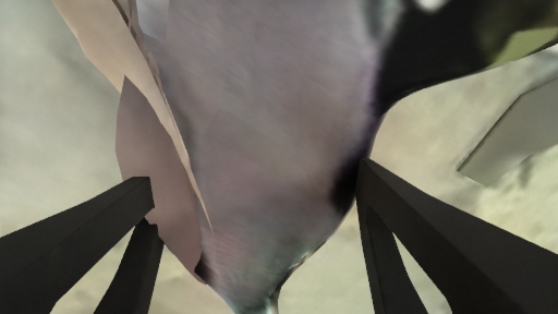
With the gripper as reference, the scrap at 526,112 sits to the right.
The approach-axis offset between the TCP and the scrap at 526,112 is 6.1 centimeters.
